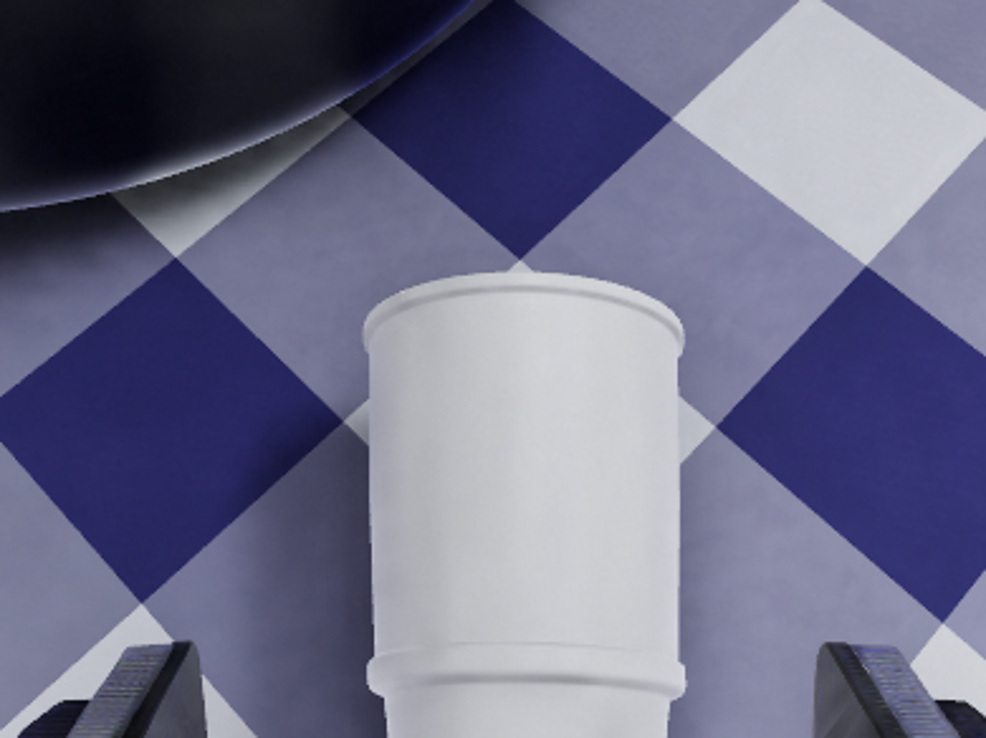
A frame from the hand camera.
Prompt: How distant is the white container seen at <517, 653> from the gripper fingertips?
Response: ~11mm

